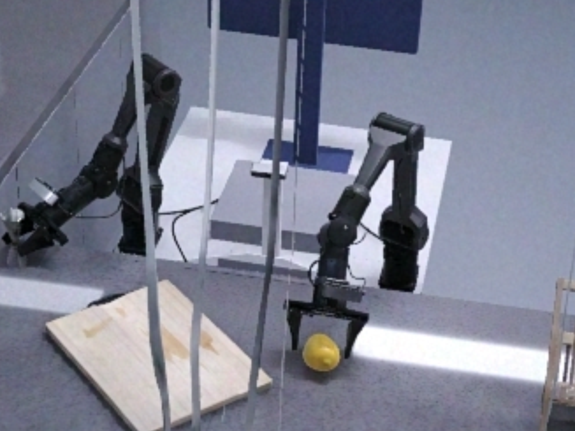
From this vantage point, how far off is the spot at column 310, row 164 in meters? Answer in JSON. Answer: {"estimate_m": 3.32}
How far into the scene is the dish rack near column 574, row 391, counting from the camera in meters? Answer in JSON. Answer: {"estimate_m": 2.10}
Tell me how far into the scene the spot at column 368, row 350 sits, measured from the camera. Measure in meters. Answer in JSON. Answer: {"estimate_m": 2.59}
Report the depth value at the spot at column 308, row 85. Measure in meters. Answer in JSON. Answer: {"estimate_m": 3.20}
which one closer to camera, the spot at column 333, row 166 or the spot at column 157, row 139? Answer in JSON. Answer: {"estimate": "spot at column 157, row 139"}
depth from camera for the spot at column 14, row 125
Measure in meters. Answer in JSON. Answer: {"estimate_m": 3.26}
